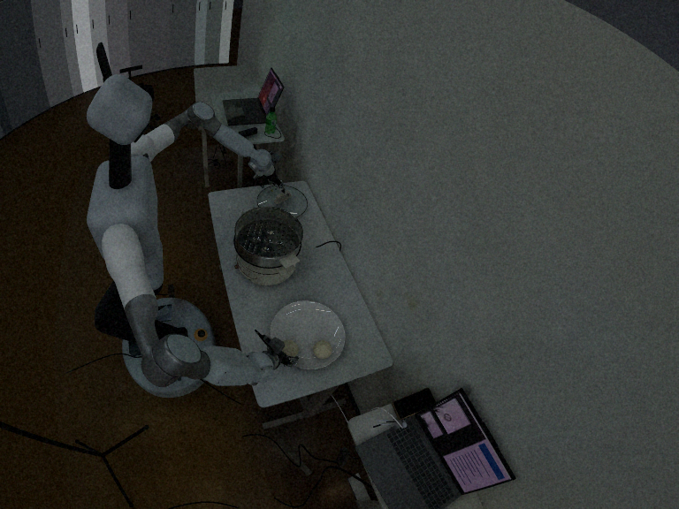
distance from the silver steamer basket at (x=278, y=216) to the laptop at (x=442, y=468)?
~1.25 m
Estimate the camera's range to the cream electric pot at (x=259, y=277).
~1.40 m
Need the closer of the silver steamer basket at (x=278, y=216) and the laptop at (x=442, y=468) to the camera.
the laptop
